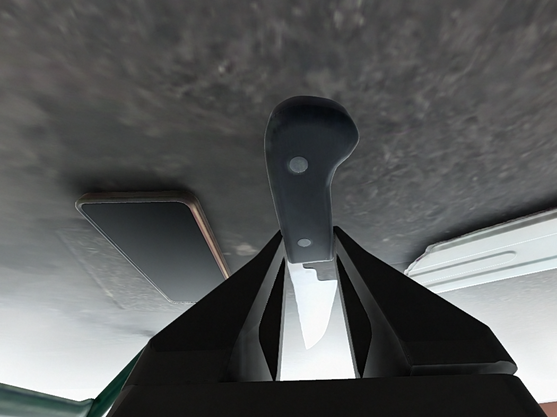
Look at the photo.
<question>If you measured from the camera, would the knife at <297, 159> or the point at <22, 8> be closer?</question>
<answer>the knife at <297, 159></answer>
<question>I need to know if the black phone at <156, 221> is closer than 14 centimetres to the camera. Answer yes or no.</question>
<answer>no</answer>
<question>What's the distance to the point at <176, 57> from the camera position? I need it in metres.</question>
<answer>roughly 0.105 metres</answer>
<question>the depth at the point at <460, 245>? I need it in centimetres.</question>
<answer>roughly 17.5 centimetres</answer>
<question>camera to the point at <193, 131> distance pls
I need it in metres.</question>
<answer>roughly 0.132 metres</answer>
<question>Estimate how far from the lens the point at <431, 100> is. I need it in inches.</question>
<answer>roughly 4.1 inches</answer>
